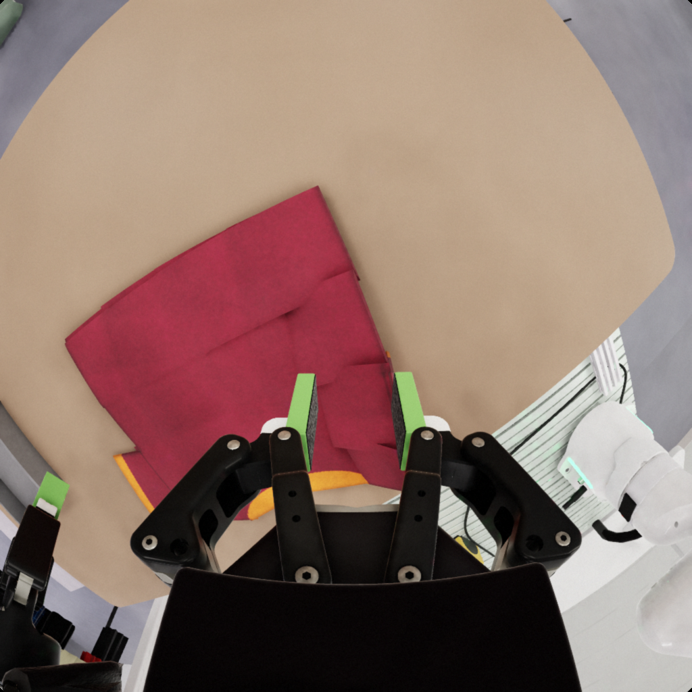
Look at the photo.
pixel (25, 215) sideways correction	Left by 34.4 cm
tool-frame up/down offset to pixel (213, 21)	Up by 26.2 cm
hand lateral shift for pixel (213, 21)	Left by 12.2 cm
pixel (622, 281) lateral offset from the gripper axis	Right by 29.2 cm
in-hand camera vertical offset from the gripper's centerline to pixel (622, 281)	Up by 2.9 cm
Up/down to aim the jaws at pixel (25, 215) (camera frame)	Up
